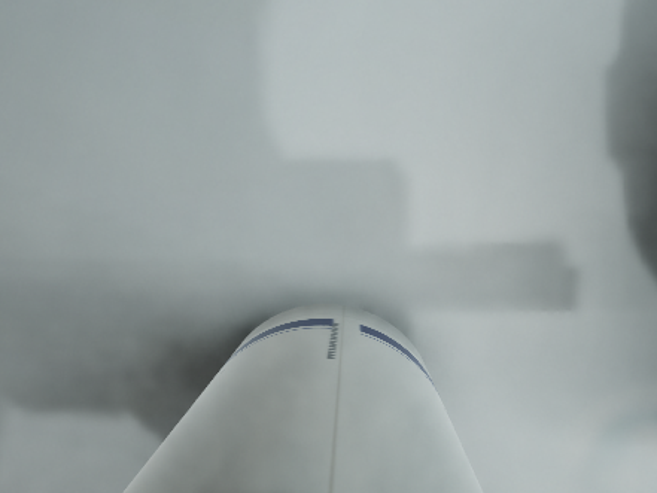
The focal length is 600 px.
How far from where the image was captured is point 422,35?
127mm

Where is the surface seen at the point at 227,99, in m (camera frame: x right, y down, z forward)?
(-0.022, -0.032, 0.133)

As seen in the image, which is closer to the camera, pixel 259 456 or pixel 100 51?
pixel 259 456

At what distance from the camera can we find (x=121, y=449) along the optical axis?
6.21 inches

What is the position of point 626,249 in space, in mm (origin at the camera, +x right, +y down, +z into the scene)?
(68, 1, 136)

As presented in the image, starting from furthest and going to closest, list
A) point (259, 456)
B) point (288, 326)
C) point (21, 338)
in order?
point (21, 338) > point (288, 326) > point (259, 456)

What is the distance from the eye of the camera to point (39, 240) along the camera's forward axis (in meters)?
0.144

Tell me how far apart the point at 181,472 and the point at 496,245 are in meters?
0.089

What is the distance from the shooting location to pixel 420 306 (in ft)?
0.468

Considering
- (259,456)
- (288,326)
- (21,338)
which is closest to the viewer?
(259,456)

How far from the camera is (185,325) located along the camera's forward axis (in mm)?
148

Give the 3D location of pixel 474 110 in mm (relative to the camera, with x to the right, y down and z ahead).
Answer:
(32, -29, 130)

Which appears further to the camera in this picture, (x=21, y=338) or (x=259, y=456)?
(x=21, y=338)

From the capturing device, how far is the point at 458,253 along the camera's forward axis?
13.9 centimetres

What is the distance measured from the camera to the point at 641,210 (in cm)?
13.3

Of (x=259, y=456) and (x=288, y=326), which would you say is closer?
(x=259, y=456)

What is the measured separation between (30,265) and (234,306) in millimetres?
50

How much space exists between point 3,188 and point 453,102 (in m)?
0.104

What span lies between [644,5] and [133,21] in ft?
0.350

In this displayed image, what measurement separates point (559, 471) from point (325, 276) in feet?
0.257

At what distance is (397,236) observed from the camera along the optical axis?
0.454 ft

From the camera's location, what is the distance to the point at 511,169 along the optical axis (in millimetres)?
133
